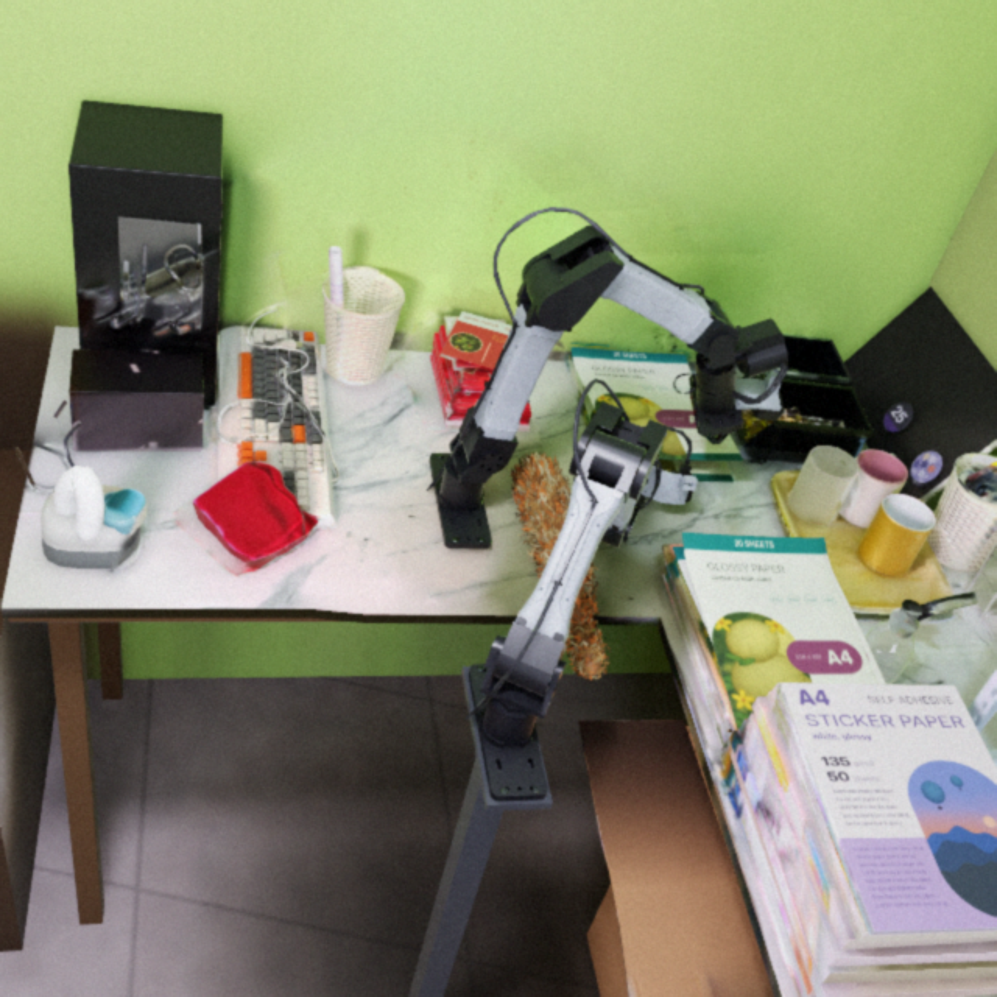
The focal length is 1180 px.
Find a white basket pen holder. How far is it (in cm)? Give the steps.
Position in the image: (363, 323)
Endpoints: (363, 269), (363, 385)
Apparent size = 385 - 269 = 116 px
Real size ≈ 18.8 cm
Depth = focal length × real size / apparent size = 1180 × 18.8 / 116 = 191.2 cm
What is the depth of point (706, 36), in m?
1.736
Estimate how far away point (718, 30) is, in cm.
173.2
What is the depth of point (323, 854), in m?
2.285
